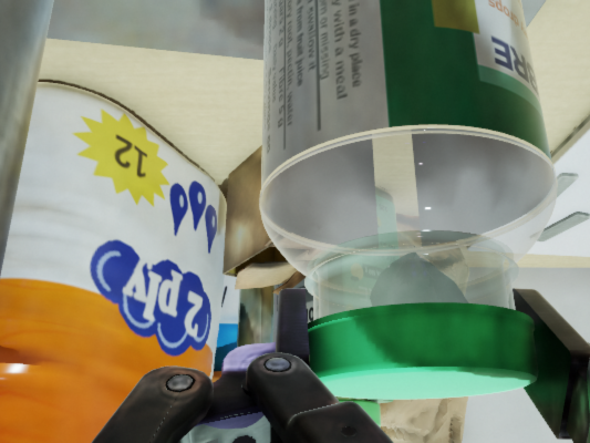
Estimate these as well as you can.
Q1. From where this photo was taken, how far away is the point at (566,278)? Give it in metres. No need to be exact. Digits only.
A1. 0.69

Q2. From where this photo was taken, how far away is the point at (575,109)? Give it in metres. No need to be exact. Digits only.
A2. 0.41

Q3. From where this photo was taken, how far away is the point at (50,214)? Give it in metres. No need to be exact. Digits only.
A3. 0.34

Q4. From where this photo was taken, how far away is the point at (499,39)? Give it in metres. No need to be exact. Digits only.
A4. 0.15

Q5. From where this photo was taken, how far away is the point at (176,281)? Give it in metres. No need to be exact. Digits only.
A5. 0.43

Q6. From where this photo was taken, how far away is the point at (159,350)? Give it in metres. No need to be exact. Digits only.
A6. 0.40

